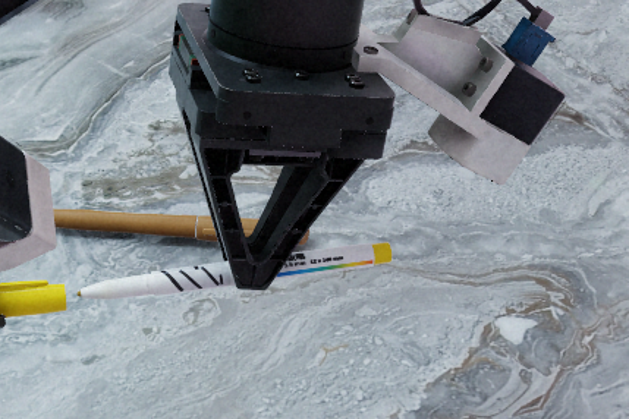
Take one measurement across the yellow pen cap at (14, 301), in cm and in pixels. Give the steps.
Physical span ≈ 1.4 cm
Edges: (13, 281), (16, 316)
Span in the image = √((16 - 13)² + (316 - 281)²) = 35 px
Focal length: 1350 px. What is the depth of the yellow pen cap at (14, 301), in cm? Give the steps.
Depth = focal length · physical span / span in the image = 1350 · 1.4 / 35 = 54.0 cm
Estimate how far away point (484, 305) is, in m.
0.692
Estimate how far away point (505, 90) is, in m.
0.524
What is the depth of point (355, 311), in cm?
68.4
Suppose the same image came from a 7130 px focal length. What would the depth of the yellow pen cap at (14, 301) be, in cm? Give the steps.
Depth = focal length · physical span / span in the image = 7130 · 1.4 / 35 = 285.2 cm
